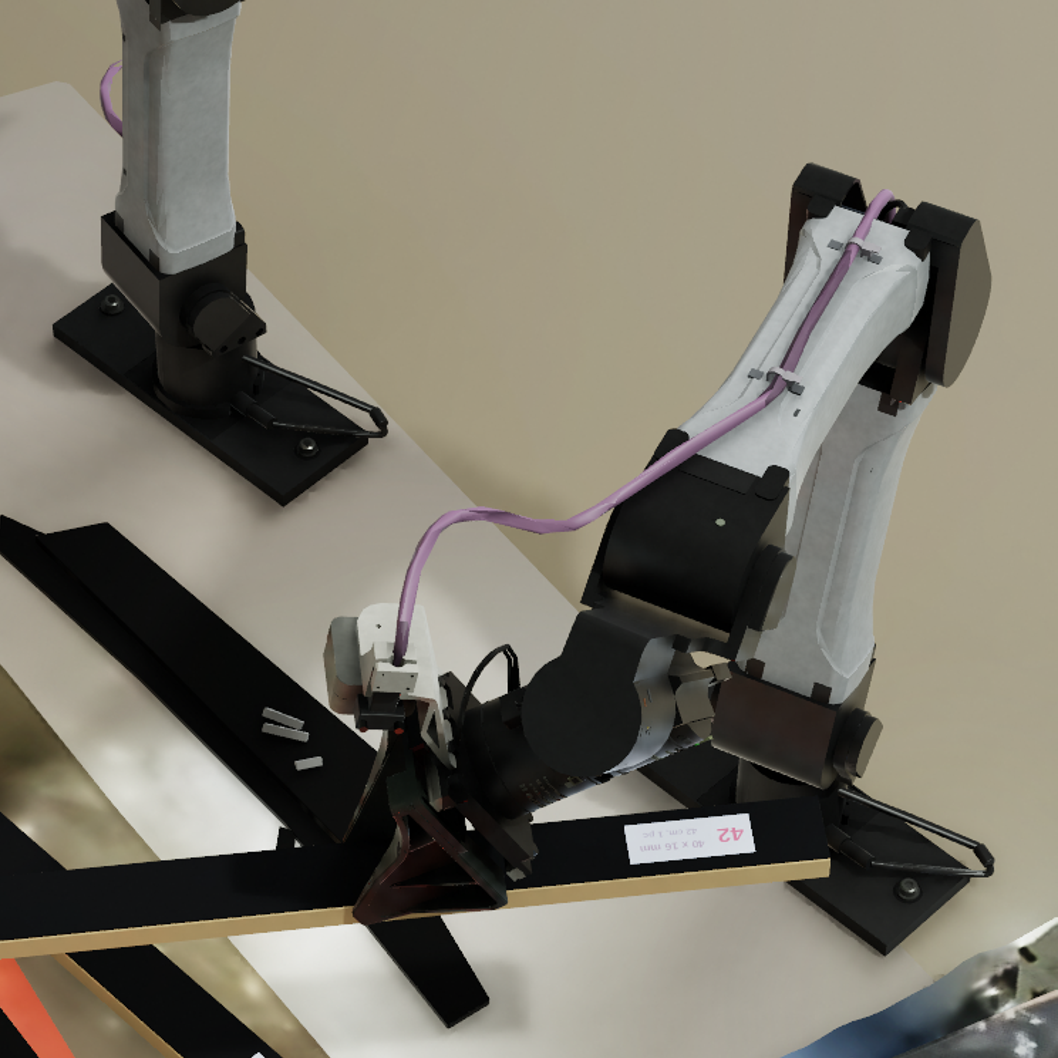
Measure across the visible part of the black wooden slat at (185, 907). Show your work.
Actual size ≈ 4.2 cm
Opposite edges: (181, 859), (189, 939)
Size in pixels = √((189 - 181)² + (939 - 859)²) = 80 px
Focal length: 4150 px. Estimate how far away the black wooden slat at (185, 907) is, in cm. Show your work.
Depth = focal length · actual size / size in pixels = 4150 · 4.2 / 80 = 217.9 cm
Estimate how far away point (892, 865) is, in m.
2.326
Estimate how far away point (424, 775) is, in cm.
195.7
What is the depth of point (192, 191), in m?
2.418
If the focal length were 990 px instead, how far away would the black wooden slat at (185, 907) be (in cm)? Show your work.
Depth = focal length · actual size / size in pixels = 990 · 4.2 / 80 = 52.0 cm
